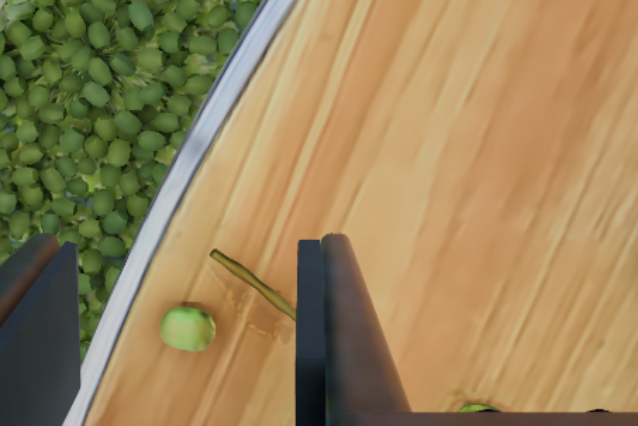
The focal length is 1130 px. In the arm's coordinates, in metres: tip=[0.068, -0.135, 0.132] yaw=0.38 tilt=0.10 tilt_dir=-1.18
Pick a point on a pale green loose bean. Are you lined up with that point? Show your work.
Pale green loose bean: pixel (188, 326)
Spot straight below the gripper: (239, 95)
Error right in the image ≈ -0.013 m
Error up in the image ≈ -0.056 m
Image right, in the arm's axes = (cos(yaw), sin(yaw)) = (cos(0.38), sin(0.38)) = (0.929, 0.371)
Image up, in the arm's axes = (-sin(yaw), cos(yaw)) = (-0.371, 0.929)
Move = error right × image right + error up × image up = -0.013 × (0.929, 0.371) + (-0.056) × (-0.371, 0.929) = (0.009, -0.057) m
Goal = tip + move = (0.068, -0.135) + (0.009, -0.057) = (0.077, -0.192) m
Distance to move = √(0.009² + (-0.057)²) = 0.058 m
Lined up (within 0.02 m)? 0.058 ≥ 0.02, so no
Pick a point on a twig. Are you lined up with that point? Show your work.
Twig: pixel (278, 303)
Spot straight below the gripper: (239, 95)
Error right in the image ≈ 0.009 m
Error up in the image ≈ -0.053 m
Image right, in the arm's axes = (cos(yaw), sin(yaw)) = (cos(0.38), sin(0.38)) = (0.929, 0.371)
Image up, in the arm's axes = (-sin(yaw), cos(yaw)) = (-0.371, 0.929)
Move = error right × image right + error up × image up = 0.009 × (0.929, 0.371) + (-0.053) × (-0.371, 0.929) = (0.028, -0.046) m
Goal = tip + move = (0.068, -0.135) + (0.028, -0.046) = (0.096, -0.181) m
Distance to move = √(0.028² + (-0.046)²) = 0.054 m
Lined up (within 0.02 m)? 0.054 ≥ 0.02, so no
